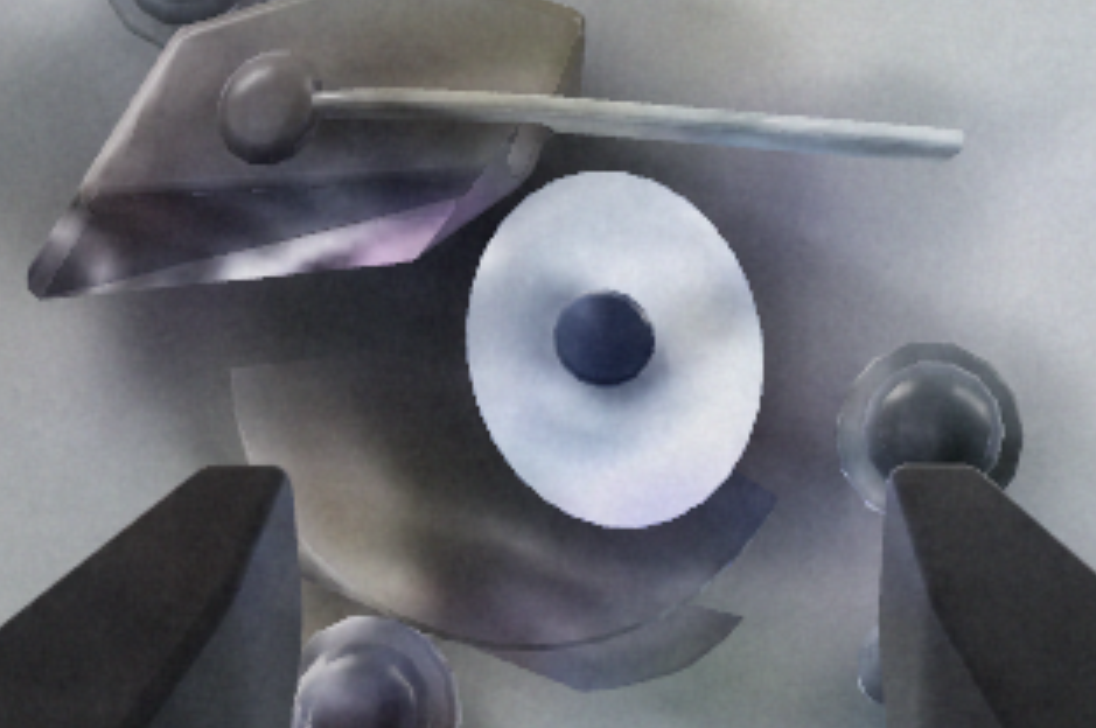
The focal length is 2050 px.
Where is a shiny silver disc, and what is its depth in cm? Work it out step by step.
Location: (590, 474)
Edge pixels: (614, 171), (614, 525)
Size in pixels = 525 - 171 = 354 px
Actual size ≈ 2.1 cm
Distance = focal length * actual size / size in pixels = 2050 * 2.1 / 354 = 12.2 cm
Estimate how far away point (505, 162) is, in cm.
12.8
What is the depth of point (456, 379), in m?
0.137
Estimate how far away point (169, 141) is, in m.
0.127
